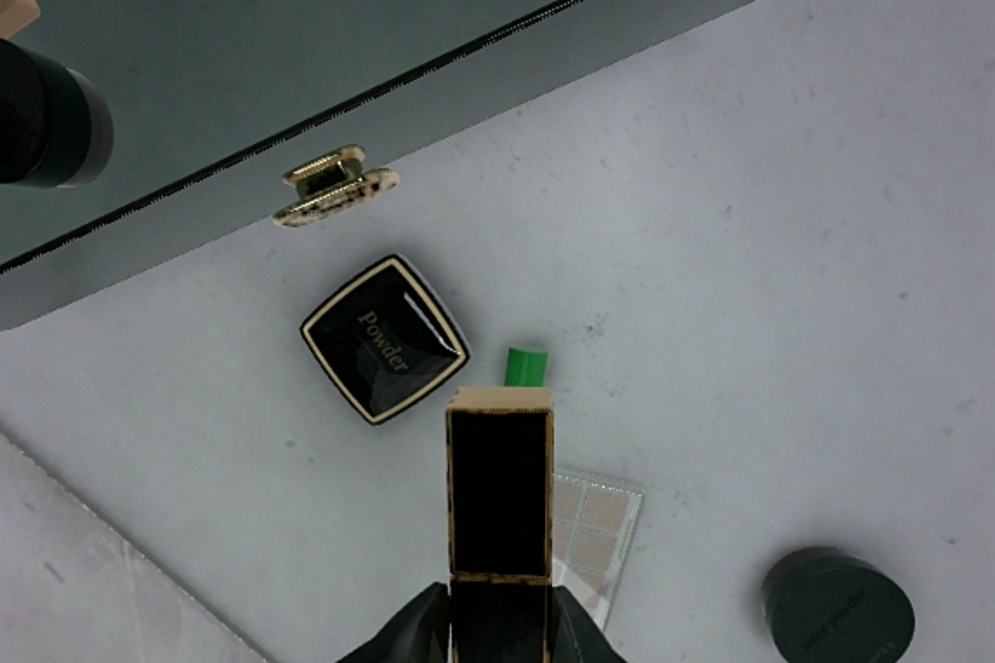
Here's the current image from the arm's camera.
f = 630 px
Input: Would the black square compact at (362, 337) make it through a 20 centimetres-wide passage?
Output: Yep
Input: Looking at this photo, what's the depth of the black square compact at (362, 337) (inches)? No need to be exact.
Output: ~12 inches
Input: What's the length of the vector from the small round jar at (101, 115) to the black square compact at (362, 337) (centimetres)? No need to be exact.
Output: ~14 centimetres
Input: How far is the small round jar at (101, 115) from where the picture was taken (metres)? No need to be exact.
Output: ~0.23 metres
